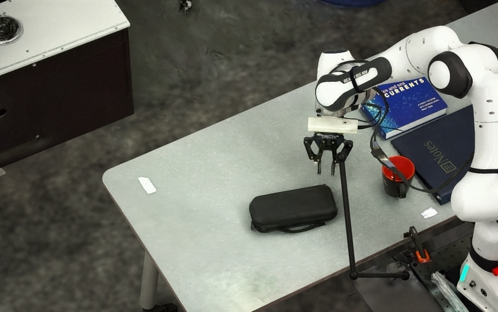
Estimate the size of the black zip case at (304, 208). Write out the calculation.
True span ≈ 23.4 cm
Endpoints: (251, 219), (336, 203)
Span in pixels = √((336 − 251)² + (219 − 203)²) = 86 px
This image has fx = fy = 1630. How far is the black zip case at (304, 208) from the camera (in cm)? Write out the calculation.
Depth = focal length × true span / span in pixels = 1630 × 23.4 / 86 = 443.5 cm
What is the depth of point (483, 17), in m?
4.93
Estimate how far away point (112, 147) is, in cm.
558.2
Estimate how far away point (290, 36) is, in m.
5.92
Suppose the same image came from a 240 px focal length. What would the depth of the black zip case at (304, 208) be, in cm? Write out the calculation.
Depth = focal length × true span / span in pixels = 240 × 23.4 / 86 = 65.3 cm
